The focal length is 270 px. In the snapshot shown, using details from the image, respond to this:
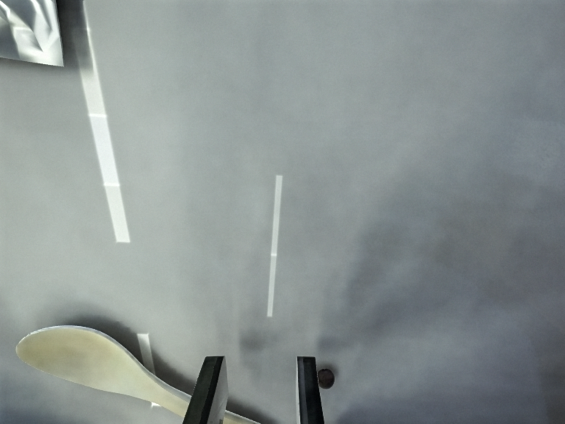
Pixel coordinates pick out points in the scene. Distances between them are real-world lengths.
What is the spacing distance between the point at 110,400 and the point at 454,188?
0.589ft

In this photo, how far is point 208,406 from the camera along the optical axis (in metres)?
0.081

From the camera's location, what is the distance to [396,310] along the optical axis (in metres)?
0.107

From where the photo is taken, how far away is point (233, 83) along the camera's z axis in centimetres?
7.3

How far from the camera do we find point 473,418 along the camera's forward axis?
0.450 feet

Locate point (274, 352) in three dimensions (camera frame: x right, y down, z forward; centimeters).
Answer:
(-0.3, 6.2, 11.7)

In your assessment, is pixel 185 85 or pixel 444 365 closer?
pixel 185 85

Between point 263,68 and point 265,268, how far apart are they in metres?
0.065

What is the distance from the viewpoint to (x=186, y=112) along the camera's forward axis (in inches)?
3.00

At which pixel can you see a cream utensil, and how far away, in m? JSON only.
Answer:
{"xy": [98, 365], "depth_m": 0.117}

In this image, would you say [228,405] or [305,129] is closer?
[305,129]

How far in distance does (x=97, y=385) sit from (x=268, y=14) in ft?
0.515

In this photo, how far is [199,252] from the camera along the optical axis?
0.315 ft

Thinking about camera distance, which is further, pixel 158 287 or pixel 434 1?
pixel 158 287

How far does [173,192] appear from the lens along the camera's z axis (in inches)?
3.40

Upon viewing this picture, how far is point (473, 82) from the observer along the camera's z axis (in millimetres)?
73

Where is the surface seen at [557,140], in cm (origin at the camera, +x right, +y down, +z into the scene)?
(8.2, -2.1, 7.9)

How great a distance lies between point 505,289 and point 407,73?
0.296 ft
